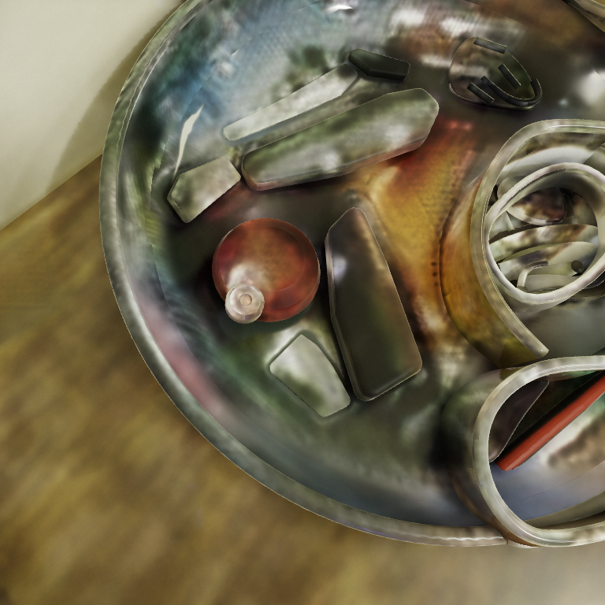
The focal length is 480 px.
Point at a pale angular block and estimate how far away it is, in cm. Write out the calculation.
Pixel: (208, 187)
Endpoints: (189, 170), (214, 200)
Size in pixels = sqrt((214 - 189)**2 + (200 - 170)**2) = 39 px
Physical size ~ 1.7 cm
Distance = focal length * physical size / size in pixels = 480 * 1.7 / 39 = 20.9 cm
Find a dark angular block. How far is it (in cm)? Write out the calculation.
Pixel: (373, 309)
Endpoints: (333, 224), (392, 387)
Size in pixels = sqrt((392 - 333)**2 + (387 - 224)**2) = 173 px
Physical size ~ 7.7 cm
Distance = focal length * physical size / size in pixels = 480 * 7.7 / 173 = 21.4 cm
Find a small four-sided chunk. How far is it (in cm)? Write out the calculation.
Pixel: (314, 391)
Endpoints: (284, 349), (342, 407)
Size in pixels = sqrt((342 - 284)**2 + (407 - 349)**2) = 82 px
Physical size ~ 3.5 cm
Distance = focal length * physical size / size in pixels = 480 * 3.5 / 82 = 20.5 cm
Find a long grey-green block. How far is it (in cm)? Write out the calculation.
Pixel: (350, 138)
Endpoints: (332, 116), (351, 171)
Size in pixels = sqrt((351 - 332)**2 + (171 - 116)**2) = 58 px
Physical size ~ 2.8 cm
Distance = focal length * physical size / size in pixels = 480 * 2.8 / 58 = 23.2 cm
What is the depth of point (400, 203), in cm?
24.4
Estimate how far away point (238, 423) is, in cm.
18.1
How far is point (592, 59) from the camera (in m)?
0.25
